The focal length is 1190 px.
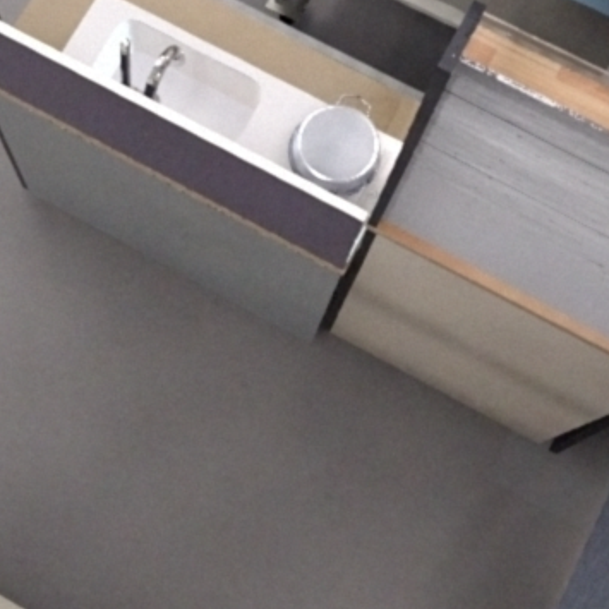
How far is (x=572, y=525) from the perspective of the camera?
5.700 feet

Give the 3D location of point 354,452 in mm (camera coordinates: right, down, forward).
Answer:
(70, 211, 1736)

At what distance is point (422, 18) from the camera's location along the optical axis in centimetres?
189.9

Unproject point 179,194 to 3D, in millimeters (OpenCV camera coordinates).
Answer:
(-148, -130, 1394)

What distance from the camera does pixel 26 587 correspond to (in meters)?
1.658

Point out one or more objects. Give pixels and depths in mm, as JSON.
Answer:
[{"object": "silver pot", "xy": [330, 139], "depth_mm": 1240}]

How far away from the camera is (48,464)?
1697 millimetres

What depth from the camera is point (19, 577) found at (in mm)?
1660

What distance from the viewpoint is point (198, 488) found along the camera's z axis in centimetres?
170.7

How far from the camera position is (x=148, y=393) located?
1.731 meters

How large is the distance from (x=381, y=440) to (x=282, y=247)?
1.523 feet

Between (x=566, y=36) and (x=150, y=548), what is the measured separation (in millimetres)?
912

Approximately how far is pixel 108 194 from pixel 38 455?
406mm

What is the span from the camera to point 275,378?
1751mm

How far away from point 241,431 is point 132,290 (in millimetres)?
263
